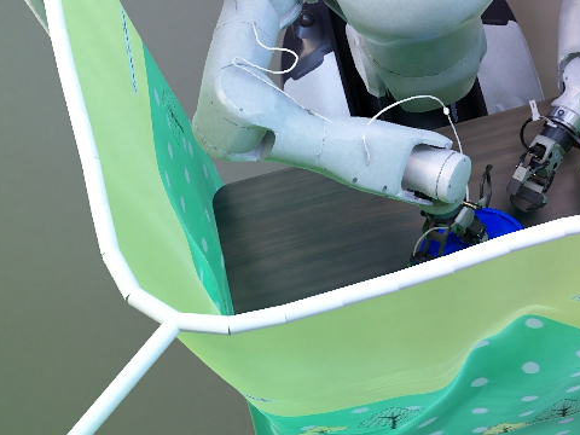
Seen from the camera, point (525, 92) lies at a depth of 2.58 m.
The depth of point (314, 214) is 2.12 m.
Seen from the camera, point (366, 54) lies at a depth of 2.05 m.
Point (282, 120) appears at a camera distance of 1.52 m.
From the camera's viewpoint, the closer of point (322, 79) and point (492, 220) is point (492, 220).
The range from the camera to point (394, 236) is 2.08 m.
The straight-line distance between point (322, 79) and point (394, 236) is 0.70 m.
